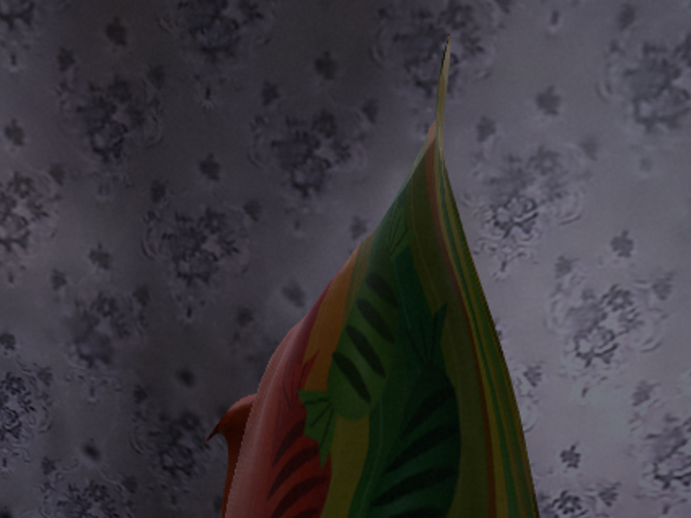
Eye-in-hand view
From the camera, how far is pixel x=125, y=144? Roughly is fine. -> Around 48cm
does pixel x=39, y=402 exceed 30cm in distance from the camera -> Yep
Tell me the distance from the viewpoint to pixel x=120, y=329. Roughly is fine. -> Around 51cm
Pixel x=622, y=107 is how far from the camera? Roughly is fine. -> Around 42cm
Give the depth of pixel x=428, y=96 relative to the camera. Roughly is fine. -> Around 44cm
